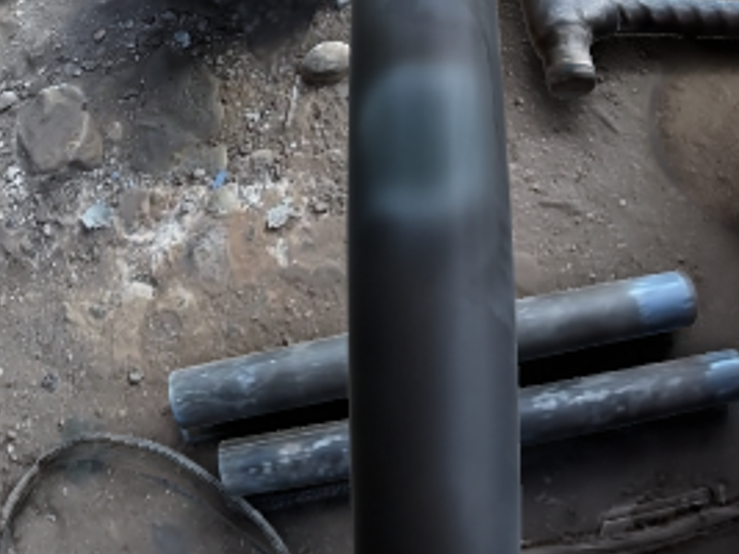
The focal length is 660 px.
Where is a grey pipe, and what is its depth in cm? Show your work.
Location: (233, 378)
Edge pixels: (255, 351), (267, 412)
Apparent size = √((267 − 255)² + (412 − 351)²) = 62 px
Physical size ≈ 3.0 cm
Distance = focal length × physical size / apparent size = 660 × 3.0 / 62 = 31.9 cm
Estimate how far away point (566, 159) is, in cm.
35.0
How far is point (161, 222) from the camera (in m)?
0.342
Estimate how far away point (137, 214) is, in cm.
34.0
